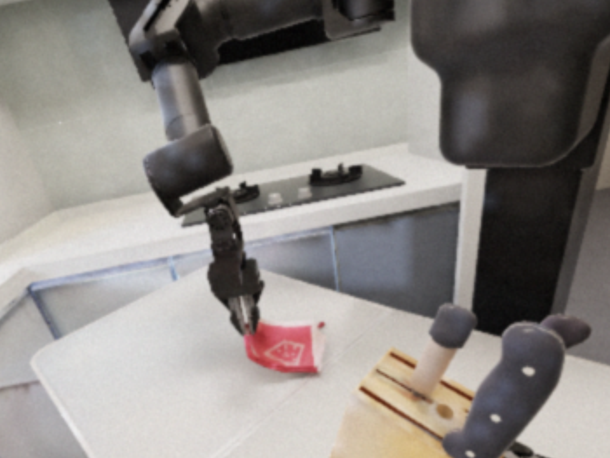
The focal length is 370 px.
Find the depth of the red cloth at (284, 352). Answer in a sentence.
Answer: The depth is 66.0 centimeters.
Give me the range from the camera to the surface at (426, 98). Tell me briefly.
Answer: Maybe 159.7 centimeters.
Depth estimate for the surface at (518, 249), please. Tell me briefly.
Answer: Approximately 80.5 centimeters.
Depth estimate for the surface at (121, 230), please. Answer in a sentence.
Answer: Its depth is about 126.2 centimeters.
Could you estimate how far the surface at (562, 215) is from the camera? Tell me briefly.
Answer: 74.5 centimeters, roughly.
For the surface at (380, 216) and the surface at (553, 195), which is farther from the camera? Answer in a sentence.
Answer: The surface at (380, 216) is the farther one.
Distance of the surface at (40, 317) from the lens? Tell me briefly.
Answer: Roughly 108.2 centimeters.
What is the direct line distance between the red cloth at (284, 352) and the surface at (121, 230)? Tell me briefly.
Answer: ~88.6 centimeters
